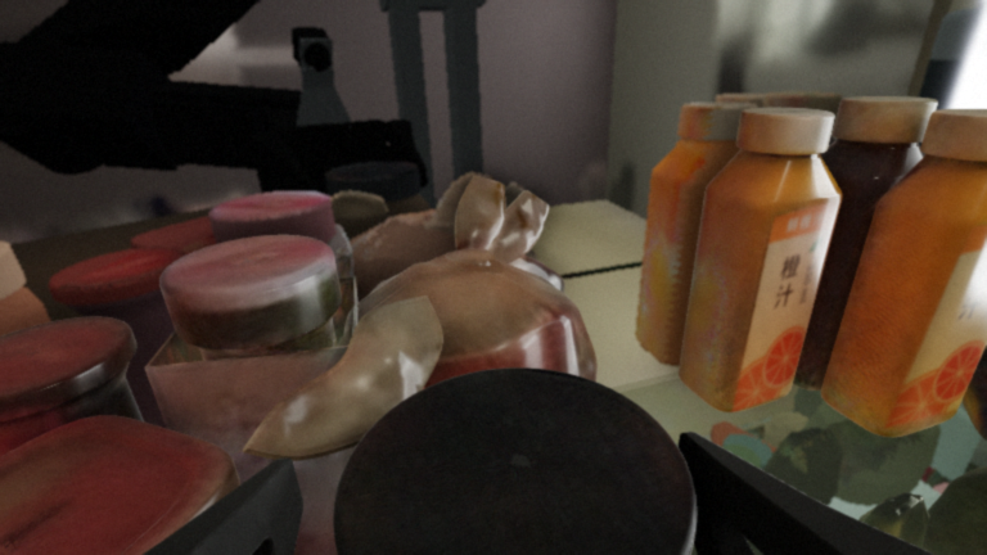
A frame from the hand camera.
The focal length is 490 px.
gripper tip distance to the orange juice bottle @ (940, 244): 23 cm.
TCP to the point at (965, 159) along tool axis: 12 cm.
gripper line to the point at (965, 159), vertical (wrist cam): 4 cm up.
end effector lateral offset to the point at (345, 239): 6 cm left.
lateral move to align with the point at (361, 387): 3 cm left.
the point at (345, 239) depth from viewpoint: 22 cm.
